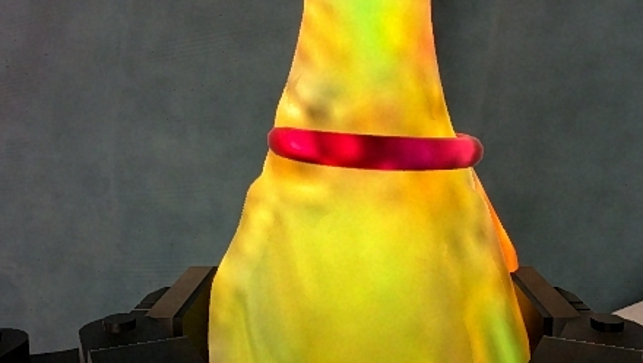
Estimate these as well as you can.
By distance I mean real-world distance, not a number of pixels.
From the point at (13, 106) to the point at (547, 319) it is 310 millimeters.
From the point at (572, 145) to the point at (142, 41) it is 220 millimeters.
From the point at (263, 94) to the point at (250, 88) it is 7 millimeters.
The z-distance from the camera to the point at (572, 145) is 338 millimeters.
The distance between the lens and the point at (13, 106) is 349 millimeters.
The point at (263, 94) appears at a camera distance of 342 millimeters.
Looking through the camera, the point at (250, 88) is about 342 millimeters away.
